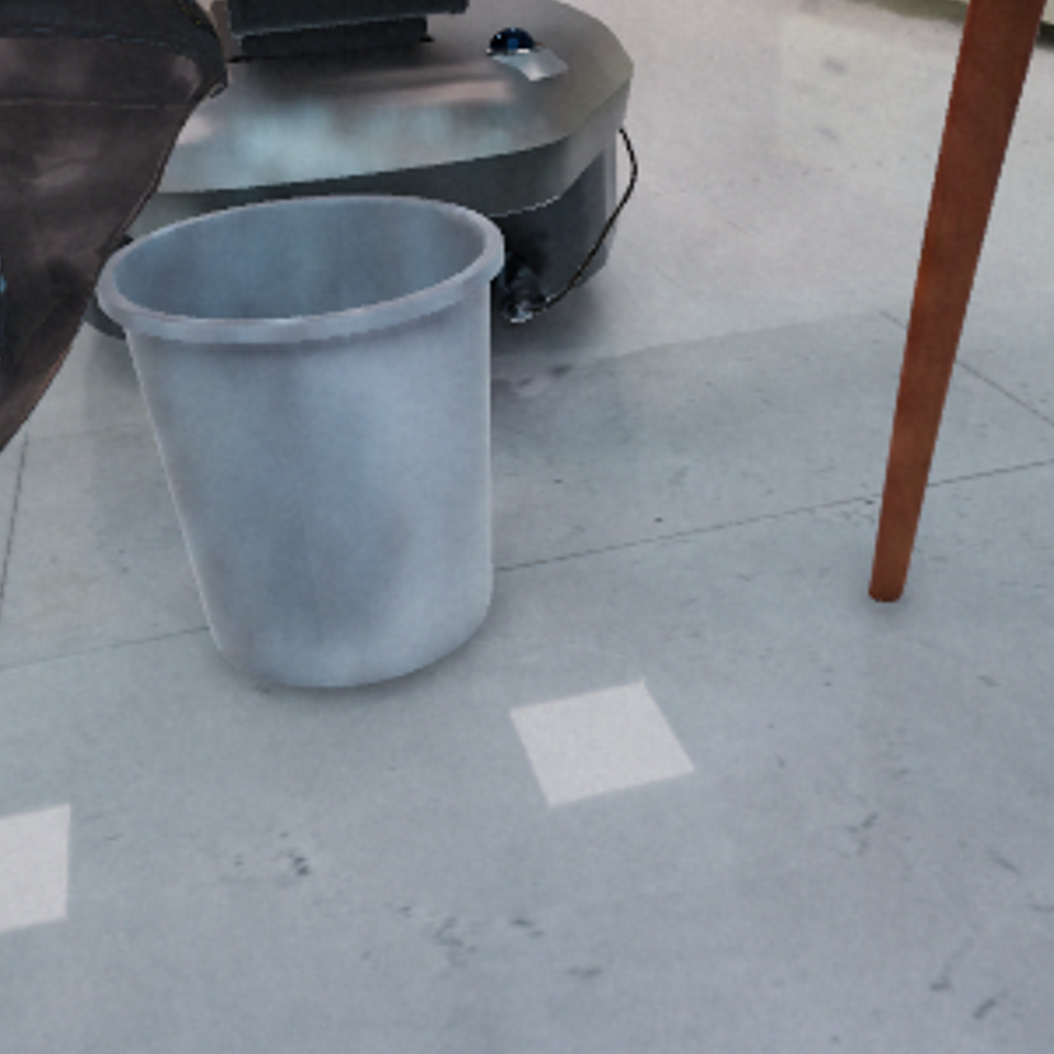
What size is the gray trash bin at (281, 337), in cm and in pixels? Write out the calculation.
Physical span ~ 30.9 cm
Edge pixels: (299, 200), (299, 685)
Span in the image = 685 - 200 = 485 px
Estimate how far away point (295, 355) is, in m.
0.641
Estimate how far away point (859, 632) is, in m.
0.775
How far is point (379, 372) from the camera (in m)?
0.659
